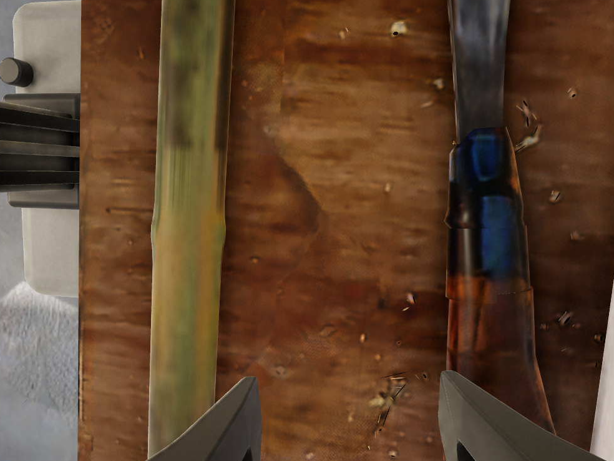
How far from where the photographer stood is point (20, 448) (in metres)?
1.093

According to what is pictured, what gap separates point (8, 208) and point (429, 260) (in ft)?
3.522

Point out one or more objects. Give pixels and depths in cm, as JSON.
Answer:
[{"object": "machete", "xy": [489, 342], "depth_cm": 16.5}]

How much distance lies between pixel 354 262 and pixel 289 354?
0.048 m

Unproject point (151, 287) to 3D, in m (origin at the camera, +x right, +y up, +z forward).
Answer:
(-0.068, -0.025, 0.218)

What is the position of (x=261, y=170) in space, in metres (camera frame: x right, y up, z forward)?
(-0.018, 0.024, 0.202)

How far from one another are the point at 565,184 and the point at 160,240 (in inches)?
5.86

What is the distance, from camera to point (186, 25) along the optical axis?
0.569 ft

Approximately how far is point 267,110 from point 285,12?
0.124 feet

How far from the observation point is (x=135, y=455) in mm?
229

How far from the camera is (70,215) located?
2.570 feet

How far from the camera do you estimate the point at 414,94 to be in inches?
7.35

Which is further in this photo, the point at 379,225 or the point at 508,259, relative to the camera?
the point at 379,225

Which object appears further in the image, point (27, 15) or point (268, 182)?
point (27, 15)

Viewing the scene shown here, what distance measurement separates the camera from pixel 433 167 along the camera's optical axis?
188mm

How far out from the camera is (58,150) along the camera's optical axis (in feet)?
2.049

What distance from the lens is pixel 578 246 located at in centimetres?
18.1
